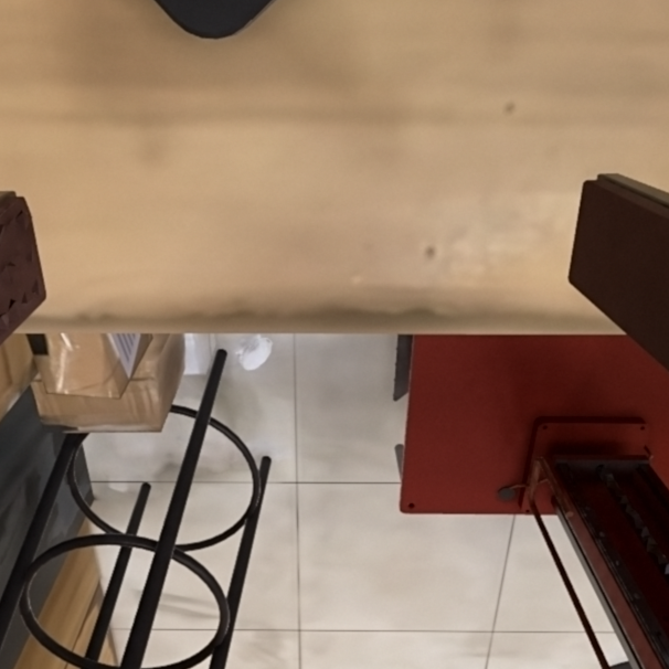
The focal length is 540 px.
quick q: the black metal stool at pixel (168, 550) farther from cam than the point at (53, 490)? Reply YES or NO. NO
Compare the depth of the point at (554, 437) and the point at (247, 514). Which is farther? point at (247, 514)
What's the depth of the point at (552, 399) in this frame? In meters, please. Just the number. 0.858
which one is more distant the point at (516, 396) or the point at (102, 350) point at (516, 396)
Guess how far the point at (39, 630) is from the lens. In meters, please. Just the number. 0.885
